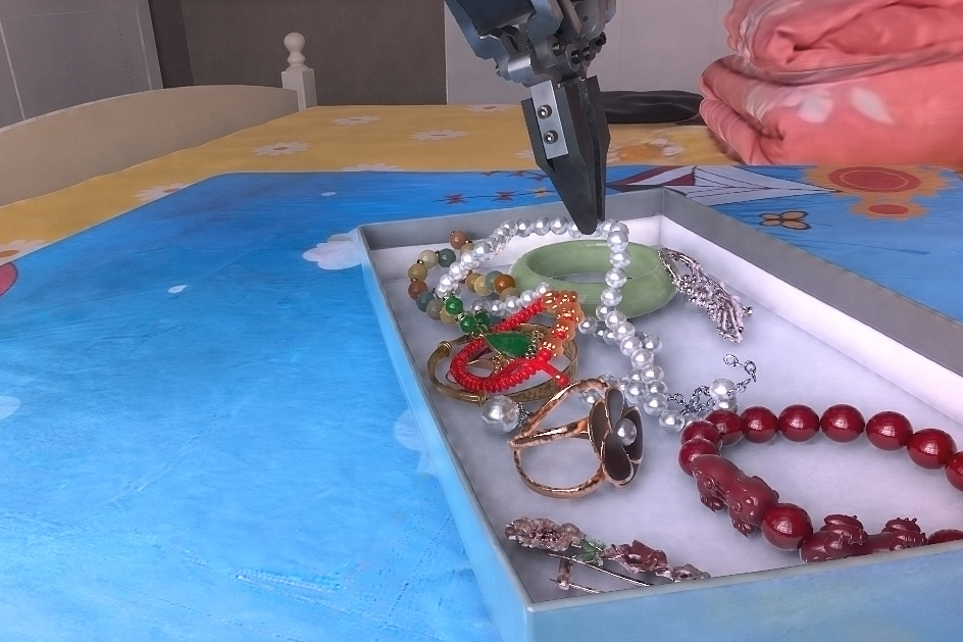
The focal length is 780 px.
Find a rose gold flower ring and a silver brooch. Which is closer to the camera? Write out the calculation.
Rose gold flower ring: at (619, 438), depth ≈ 23.6 cm
Silver brooch: at (695, 301), depth ≈ 34.1 cm
Compare the depths: 23.6 < 34.1
Closer: rose gold flower ring
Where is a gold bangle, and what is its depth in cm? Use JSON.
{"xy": [431, 374], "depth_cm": 31.6}
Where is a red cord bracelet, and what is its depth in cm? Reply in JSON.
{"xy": [553, 301], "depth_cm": 32.9}
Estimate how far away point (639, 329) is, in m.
0.348
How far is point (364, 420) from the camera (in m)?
0.302
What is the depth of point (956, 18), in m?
1.061
